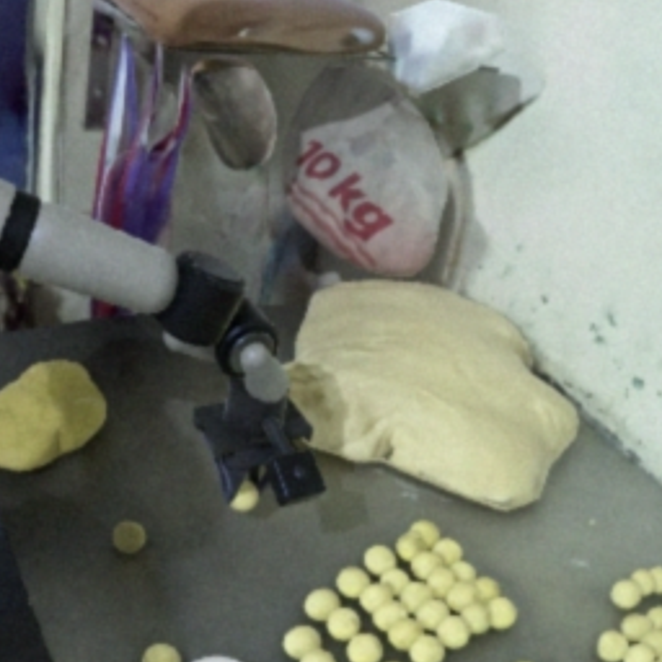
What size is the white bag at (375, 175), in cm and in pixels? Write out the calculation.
Actual size ~ 26.7 cm
Endpoints: (287, 131), (443, 209)
Size in pixels = sqrt((443 - 287)**2 + (209 - 131)**2) = 174 px
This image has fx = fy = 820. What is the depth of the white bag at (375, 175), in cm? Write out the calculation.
Depth = focal length * actual size / size in pixels = 820 * 26.7 / 174 = 125.8 cm
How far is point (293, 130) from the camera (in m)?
1.214
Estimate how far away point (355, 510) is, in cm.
91.4
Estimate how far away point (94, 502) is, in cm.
85.8
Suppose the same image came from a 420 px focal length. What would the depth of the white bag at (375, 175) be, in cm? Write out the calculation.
Depth = focal length * actual size / size in pixels = 420 * 26.7 / 174 = 64.4 cm
